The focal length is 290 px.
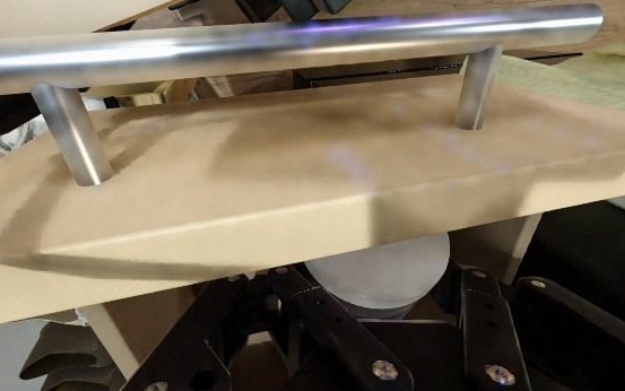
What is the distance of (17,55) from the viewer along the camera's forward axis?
5.8 centimetres

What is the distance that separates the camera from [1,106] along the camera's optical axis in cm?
7.6

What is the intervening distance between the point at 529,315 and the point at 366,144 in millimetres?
87

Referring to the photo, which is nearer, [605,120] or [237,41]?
[237,41]

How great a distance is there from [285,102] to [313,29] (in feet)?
0.250

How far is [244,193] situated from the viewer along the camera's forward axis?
0.236ft

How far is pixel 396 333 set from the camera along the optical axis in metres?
0.089

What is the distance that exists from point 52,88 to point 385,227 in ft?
0.293

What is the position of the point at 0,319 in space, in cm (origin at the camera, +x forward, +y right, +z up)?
(6.2, -6.9, -2.7)

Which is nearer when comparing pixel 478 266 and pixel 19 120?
pixel 19 120

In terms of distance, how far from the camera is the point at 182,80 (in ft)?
1.612

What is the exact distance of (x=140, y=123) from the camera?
12.4 cm

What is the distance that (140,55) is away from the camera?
64 millimetres

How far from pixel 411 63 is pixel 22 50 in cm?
84.0

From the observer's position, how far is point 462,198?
79mm

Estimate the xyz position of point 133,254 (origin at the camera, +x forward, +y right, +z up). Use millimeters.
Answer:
(62, -40, -13)

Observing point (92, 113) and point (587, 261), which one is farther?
point (587, 261)
